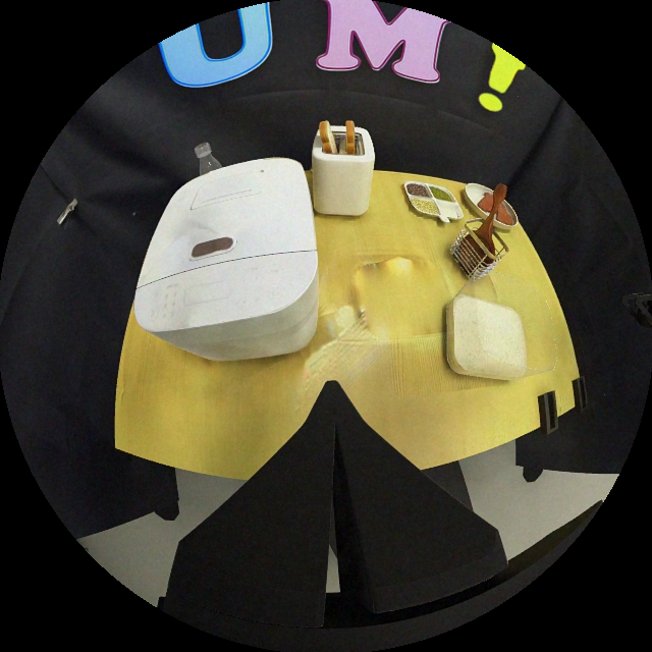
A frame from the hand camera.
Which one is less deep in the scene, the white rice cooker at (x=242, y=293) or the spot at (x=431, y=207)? The white rice cooker at (x=242, y=293)
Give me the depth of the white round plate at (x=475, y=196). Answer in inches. Approx. 21.5 inches
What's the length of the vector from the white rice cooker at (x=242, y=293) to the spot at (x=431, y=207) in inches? Approx. 21.1 inches
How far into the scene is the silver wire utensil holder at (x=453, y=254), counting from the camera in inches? Approx. 17.4 inches
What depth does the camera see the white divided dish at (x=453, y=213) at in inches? Approx. 19.9 inches
